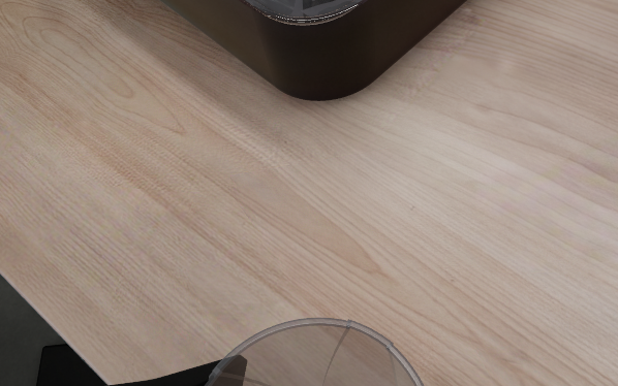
Identify the one closer to the camera: the brown tea box located at [353, 60] or point [213, 78].
The brown tea box located at [353, 60].
I want to know how far point [75, 166] is from the camera.
33.3 centimetres.
Distance from point [188, 331] to the brown tea box located at [353, 60]?
16.4 centimetres.
How far apart are point [534, 108] and point [489, 268] in real space, point to point?
9.8 centimetres.
how far between point [213, 78] and point [357, 89]
9.1 centimetres.
I need the actual distance from point [19, 142] to point [75, 166], not the on-screen one.
4.7 centimetres.
